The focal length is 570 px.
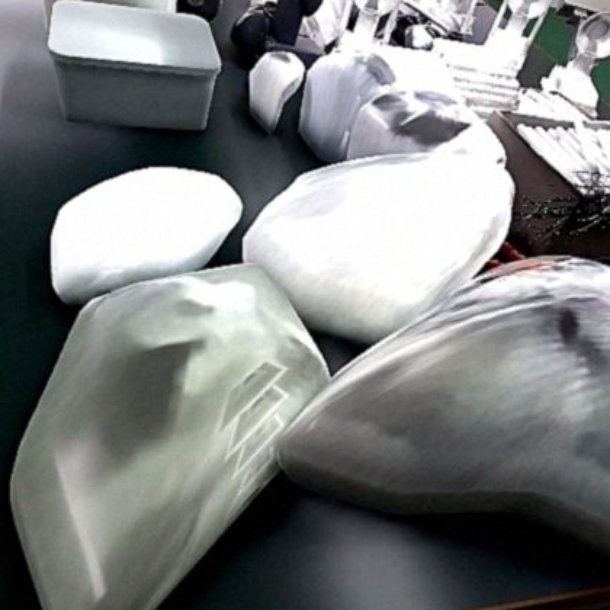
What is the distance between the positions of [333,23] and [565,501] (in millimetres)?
902

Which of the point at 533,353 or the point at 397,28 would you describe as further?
the point at 397,28

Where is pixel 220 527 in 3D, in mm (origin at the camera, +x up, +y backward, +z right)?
(-145, -381, -55)

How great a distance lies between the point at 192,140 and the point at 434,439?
0.52m

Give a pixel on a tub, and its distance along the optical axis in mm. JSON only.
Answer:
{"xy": [124, 86], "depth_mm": 696}

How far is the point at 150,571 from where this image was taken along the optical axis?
1.134ft

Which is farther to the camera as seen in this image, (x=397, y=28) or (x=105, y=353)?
(x=397, y=28)

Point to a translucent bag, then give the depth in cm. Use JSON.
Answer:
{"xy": [134, 485], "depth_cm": 37.0}

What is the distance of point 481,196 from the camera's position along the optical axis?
577 mm

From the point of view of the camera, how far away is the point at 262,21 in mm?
909

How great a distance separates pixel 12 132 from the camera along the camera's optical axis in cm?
67.6

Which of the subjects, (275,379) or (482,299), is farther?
(482,299)

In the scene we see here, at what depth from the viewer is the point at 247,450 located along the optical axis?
0.41 m

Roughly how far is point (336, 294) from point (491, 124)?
0.42m

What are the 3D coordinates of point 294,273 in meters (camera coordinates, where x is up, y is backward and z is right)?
(0.029, -0.518, -0.010)

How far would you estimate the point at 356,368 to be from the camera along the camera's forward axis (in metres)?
0.46

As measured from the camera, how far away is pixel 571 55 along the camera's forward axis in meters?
1.12

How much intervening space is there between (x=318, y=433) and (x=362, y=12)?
0.86 meters

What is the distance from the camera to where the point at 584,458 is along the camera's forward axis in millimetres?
438
